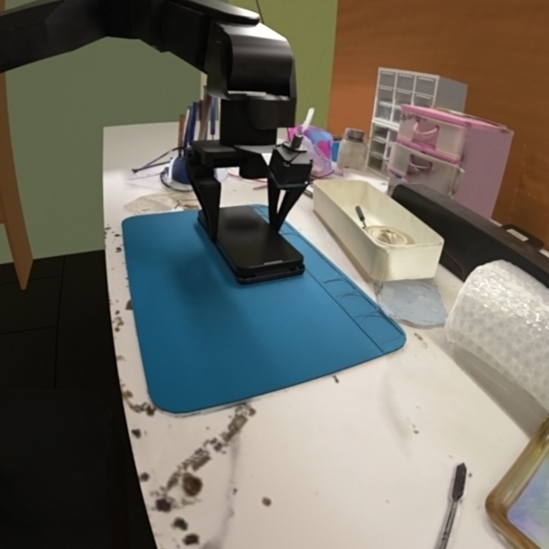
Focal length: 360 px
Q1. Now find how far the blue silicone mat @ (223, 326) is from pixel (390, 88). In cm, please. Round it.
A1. 60

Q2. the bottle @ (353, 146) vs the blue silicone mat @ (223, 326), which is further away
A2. bottle

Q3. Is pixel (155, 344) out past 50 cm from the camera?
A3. no

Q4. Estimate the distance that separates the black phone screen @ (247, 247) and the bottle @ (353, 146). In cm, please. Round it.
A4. 44

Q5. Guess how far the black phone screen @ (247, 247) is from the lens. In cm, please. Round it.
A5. 35

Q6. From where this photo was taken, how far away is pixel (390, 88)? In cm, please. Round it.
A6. 62

